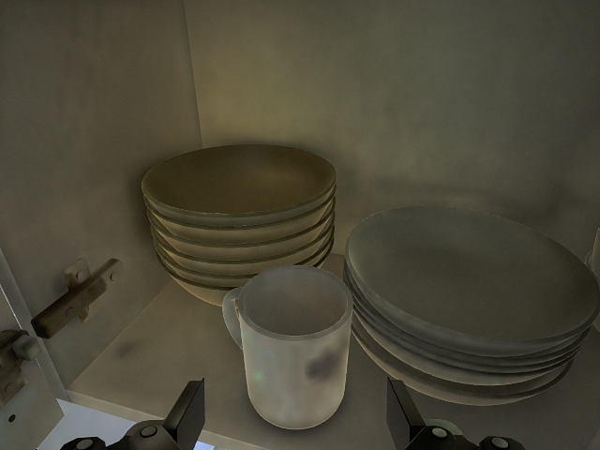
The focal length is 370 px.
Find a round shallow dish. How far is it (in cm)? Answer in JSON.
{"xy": [445, 263], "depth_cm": 38.4}
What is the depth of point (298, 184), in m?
0.435
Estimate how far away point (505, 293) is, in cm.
34.2
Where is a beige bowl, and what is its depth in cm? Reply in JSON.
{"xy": [191, 188], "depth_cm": 42.4}
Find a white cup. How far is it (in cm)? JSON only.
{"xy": [299, 359], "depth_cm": 24.8}
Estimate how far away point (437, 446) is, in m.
0.121
